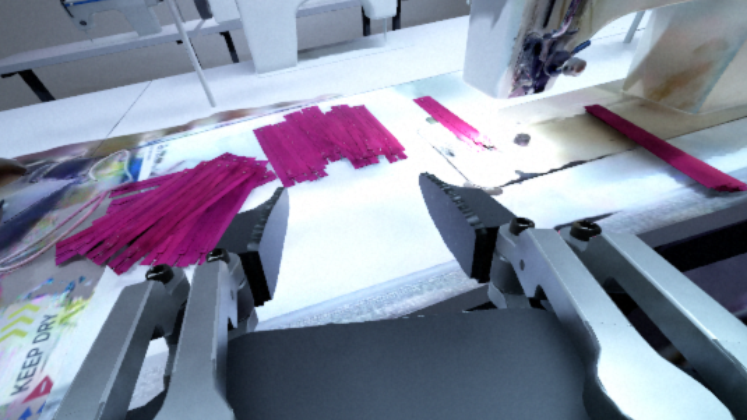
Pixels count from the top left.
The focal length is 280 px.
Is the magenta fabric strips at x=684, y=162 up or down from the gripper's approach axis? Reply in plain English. Go down.
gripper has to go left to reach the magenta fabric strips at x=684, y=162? No
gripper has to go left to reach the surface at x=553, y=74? No
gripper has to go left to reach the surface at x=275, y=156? Yes
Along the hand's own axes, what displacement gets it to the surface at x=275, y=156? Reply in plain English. The gripper should go 4.0 in left, 3.2 in down and 13.6 in forward.
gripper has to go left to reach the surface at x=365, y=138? No
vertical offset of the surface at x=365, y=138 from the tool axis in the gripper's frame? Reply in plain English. You'd move 2.1 in down.
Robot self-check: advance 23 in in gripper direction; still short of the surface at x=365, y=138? No
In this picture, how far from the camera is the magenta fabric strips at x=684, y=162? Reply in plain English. About 13.1 in from the camera.
